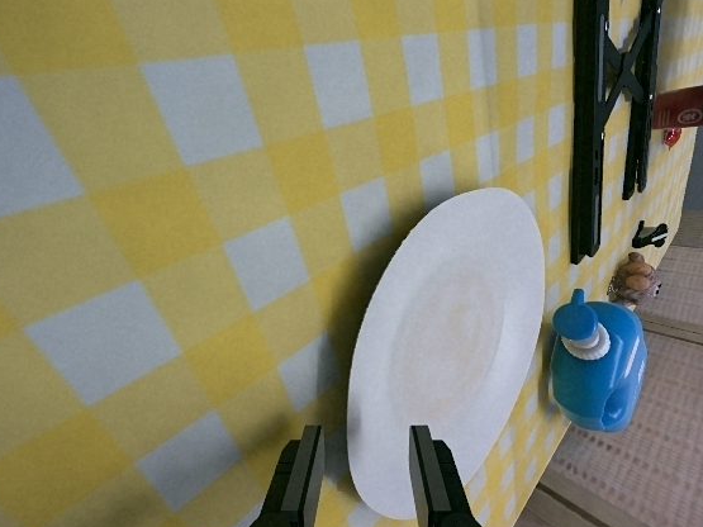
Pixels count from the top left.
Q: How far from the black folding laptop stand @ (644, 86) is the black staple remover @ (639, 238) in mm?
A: 247
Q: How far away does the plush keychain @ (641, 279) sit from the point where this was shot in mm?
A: 446
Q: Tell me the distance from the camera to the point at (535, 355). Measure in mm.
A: 328
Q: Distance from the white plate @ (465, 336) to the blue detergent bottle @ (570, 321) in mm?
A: 126
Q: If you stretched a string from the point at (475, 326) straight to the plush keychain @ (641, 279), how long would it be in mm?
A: 392
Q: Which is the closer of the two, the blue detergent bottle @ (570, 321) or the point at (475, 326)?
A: point at (475, 326)
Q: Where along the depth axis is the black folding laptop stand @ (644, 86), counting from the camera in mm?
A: 373
